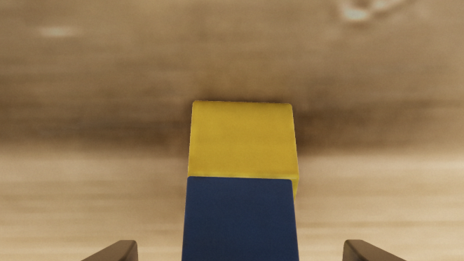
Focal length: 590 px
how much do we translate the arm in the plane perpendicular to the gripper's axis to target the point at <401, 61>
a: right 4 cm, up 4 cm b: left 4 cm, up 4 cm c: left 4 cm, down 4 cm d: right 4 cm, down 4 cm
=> a: right 4 cm, up 4 cm
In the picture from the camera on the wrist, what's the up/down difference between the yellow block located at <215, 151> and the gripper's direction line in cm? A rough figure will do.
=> Up 2 cm
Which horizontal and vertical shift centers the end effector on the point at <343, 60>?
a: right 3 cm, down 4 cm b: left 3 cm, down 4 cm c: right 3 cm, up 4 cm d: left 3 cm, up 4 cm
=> c: right 3 cm, up 4 cm
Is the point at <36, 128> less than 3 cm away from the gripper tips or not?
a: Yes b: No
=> b: No
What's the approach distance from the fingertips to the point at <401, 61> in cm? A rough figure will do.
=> 3 cm
